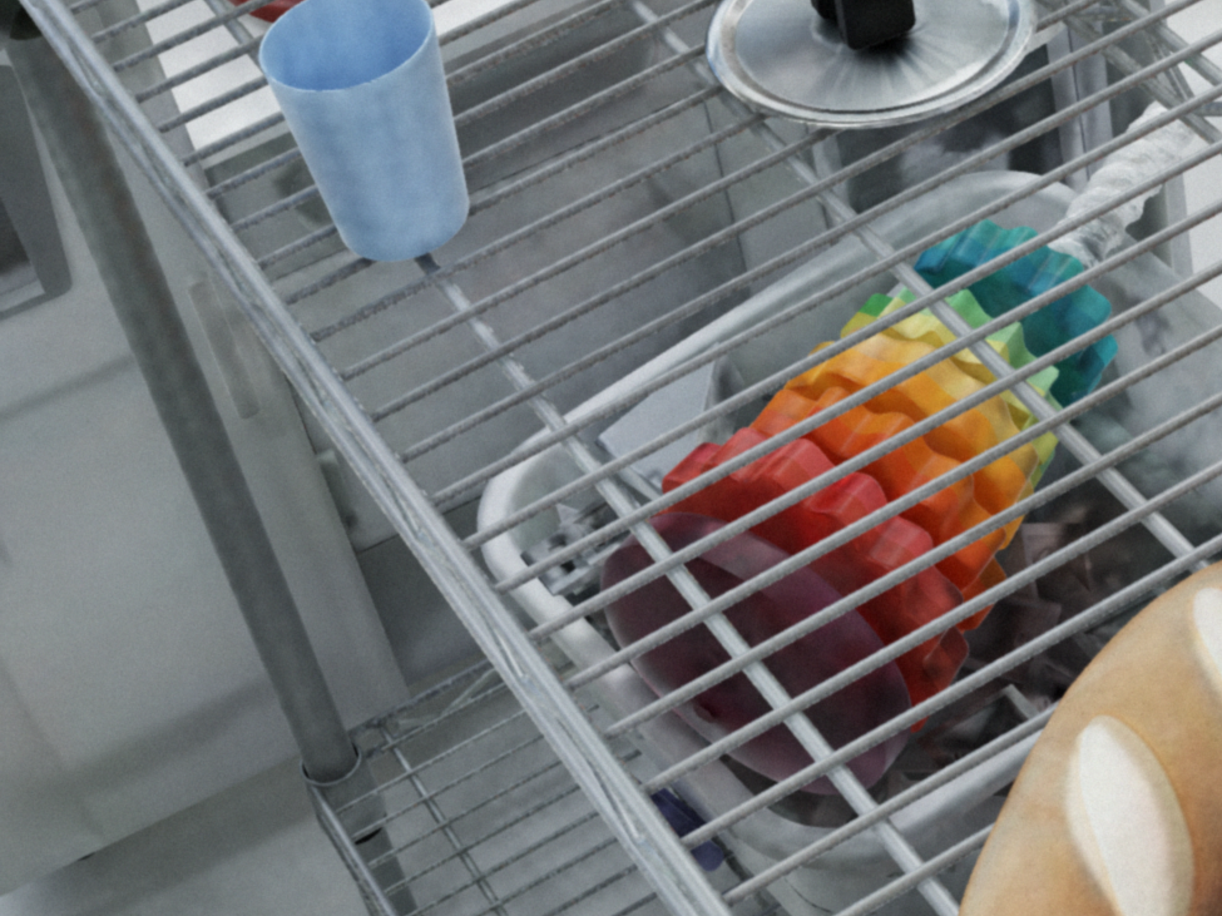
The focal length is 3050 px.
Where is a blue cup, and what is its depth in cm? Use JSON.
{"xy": [360, 118], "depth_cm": 82.3}
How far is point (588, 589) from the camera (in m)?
1.490
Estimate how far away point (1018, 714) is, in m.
1.324
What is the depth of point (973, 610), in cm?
74.0
